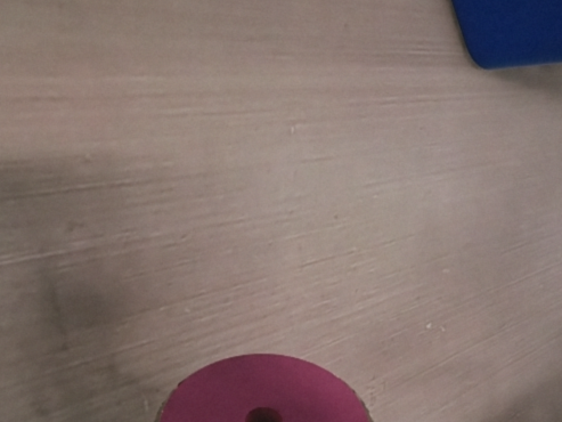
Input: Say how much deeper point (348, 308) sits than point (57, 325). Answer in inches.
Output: 4.2 inches
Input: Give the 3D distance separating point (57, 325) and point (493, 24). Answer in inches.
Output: 11.9 inches
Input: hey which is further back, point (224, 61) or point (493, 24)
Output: point (493, 24)
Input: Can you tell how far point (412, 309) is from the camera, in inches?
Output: 14.0 inches
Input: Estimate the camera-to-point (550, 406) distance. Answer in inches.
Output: 19.1 inches
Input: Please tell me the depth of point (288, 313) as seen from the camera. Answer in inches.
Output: 11.4 inches
